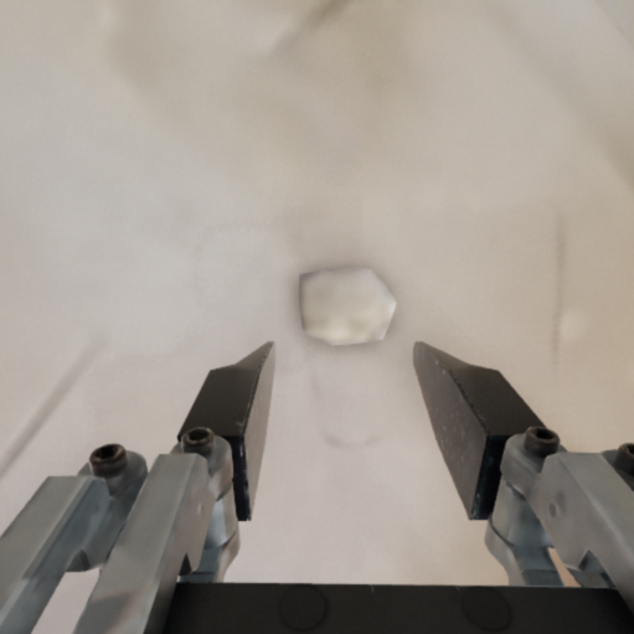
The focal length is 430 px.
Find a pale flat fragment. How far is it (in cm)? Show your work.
Location: (330, 294)
Opposite edges: (299, 308), (395, 304)
Apparent size = sqrt((395 - 299)**2 + (308 - 304)**2) = 96 px
Actual size ~ 3.7 cm
Distance from the camera = focal length * actual size / apparent size = 430 * 3.7 / 96 = 16.6 cm
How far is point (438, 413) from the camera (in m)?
0.107
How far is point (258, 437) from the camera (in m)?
0.095
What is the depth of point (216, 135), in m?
0.148
